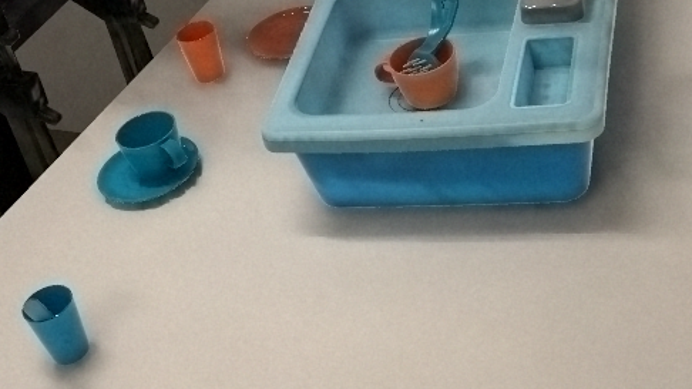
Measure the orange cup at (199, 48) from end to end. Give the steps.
Real span: about 6.3 cm
Edges: (193, 23), (208, 82)
Span in pixels = sqrt((208 - 193)^2 + (82 - 23)^2) = 61 px
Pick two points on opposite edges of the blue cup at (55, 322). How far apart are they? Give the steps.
Real span: about 6.3 cm
Edges: (39, 289), (75, 361)
Span in pixels = sqrt((75 - 39)^2 + (361 - 289)^2) = 80 px
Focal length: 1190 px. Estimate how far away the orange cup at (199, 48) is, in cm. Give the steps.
Distance from the camera = focal length * real span / span in pixels = 1190 * 6.3 / 61 = 122.9 cm
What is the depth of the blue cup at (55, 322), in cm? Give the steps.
Distance from the camera = focal length * real span / span in pixels = 1190 * 6.3 / 80 = 93.7 cm
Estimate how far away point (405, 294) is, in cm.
90.3
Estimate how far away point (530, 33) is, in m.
0.963
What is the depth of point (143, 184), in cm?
110.0
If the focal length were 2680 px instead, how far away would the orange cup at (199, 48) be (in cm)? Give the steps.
Distance from the camera = focal length * real span / span in pixels = 2680 * 6.3 / 61 = 276.8 cm
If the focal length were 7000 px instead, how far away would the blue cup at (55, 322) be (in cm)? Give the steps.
Distance from the camera = focal length * real span / span in pixels = 7000 * 6.3 / 80 = 551.2 cm
